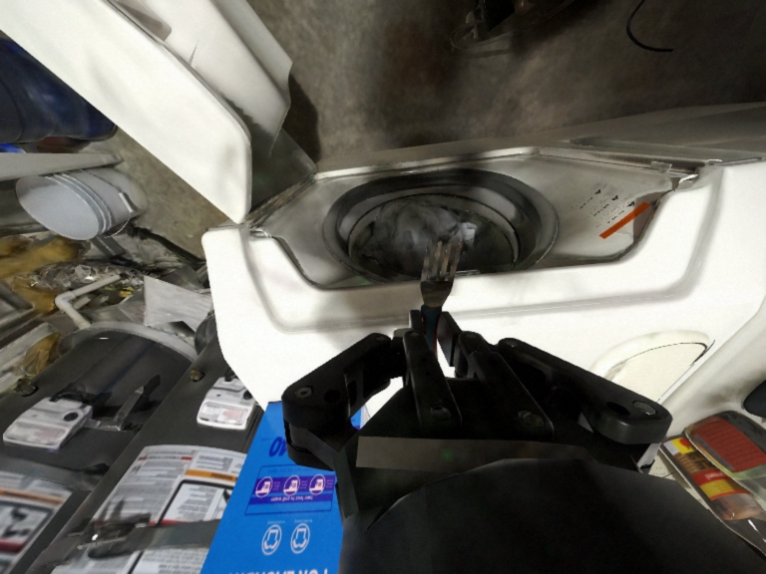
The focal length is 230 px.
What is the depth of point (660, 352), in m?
0.30
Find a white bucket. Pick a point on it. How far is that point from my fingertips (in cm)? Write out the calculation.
Where the fingertips would meet: at (429, 324), depth ~ 17.0 cm
White bucket: at (47, 198), depth ~ 90.3 cm
Ahead = object depth - fingertip depth = 90.3 - 17.0 = 73.3 cm
Right of the fingertips ~ -132.8 cm
Down from the fingertips ~ -36.7 cm
Straight-line distance = sqrt(ahead**2 + right**2 + down**2) = sqrt(73.3**2 + (-132.8)**2 + (-36.7)**2) = 156.1 cm
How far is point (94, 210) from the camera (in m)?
0.87
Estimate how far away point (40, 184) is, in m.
0.87
